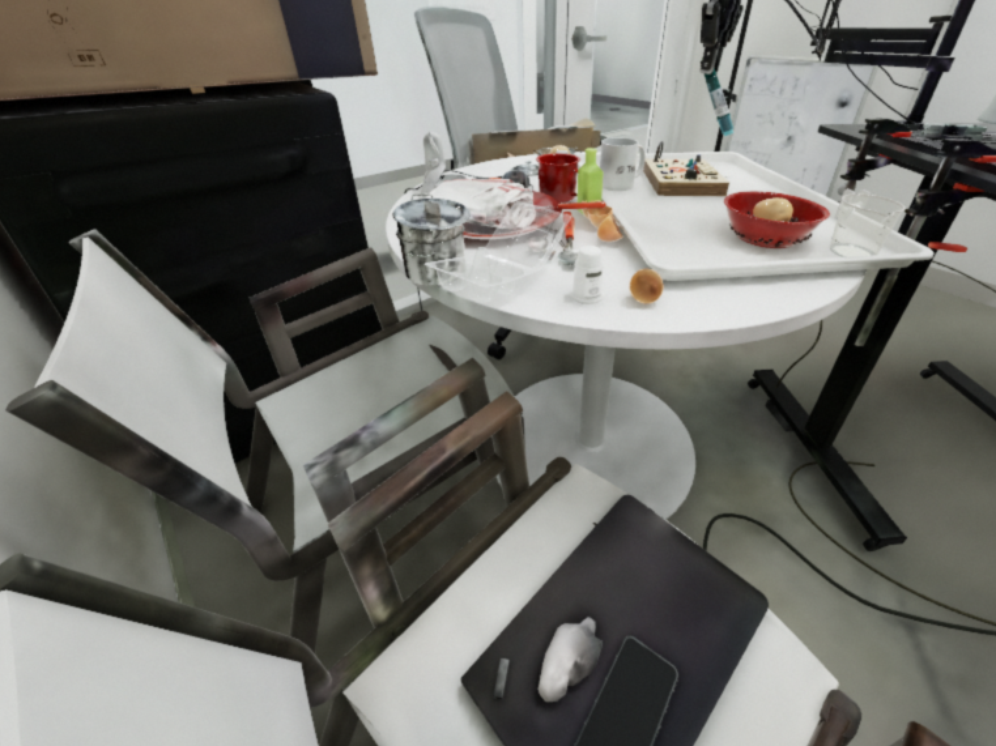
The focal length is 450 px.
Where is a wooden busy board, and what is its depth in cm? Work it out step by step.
Pixel: (702, 178)
Edge pixels: (645, 175), (722, 175)
Size in pixels = 722 - 645 = 77 px
True size: about 17.0 cm
Distance from the camera = focal length * true size / size in pixels = 450 * 17.0 / 77 = 99.4 cm
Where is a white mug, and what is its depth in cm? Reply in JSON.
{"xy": [614, 163], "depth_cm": 95.8}
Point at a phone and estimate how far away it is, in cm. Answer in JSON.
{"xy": [628, 716], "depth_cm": 49.0}
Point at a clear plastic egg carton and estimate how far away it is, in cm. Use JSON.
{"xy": [511, 263], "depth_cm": 64.3}
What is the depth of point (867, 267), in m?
0.684
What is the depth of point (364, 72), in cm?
105.3
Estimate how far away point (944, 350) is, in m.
1.723
